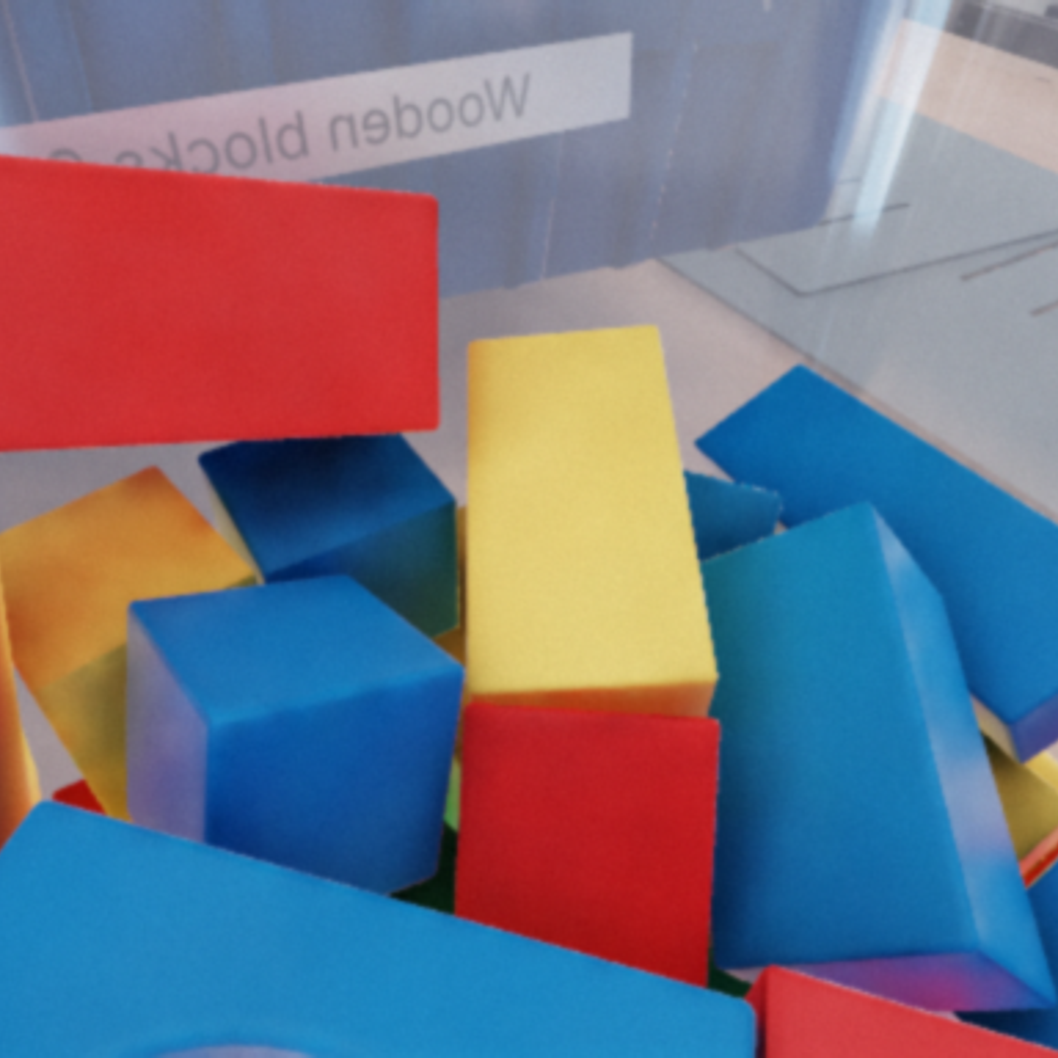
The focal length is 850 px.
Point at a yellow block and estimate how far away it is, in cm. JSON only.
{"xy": [604, 599], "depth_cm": 9.8}
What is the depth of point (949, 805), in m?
0.09
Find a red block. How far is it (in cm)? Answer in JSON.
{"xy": [312, 326], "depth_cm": 9.4}
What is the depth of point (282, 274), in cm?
9.2
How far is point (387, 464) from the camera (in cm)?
11.9
